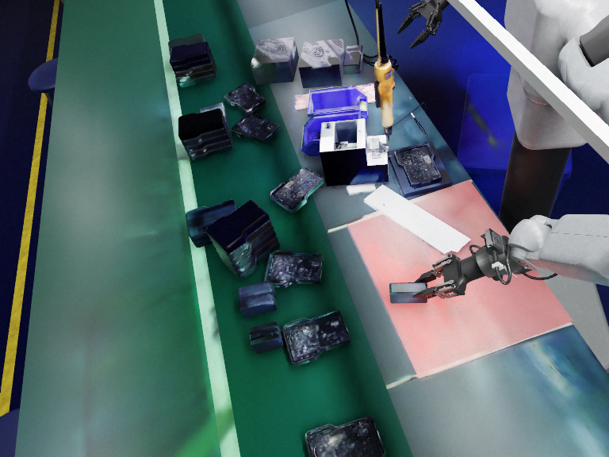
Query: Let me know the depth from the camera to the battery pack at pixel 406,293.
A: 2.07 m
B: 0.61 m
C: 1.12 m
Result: C
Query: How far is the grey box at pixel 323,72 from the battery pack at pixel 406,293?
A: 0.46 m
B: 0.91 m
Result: B
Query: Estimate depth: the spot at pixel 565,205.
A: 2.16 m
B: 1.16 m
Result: A
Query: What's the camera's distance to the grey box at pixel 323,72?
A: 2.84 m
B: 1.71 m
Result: B
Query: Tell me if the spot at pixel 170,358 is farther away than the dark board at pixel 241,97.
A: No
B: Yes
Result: A
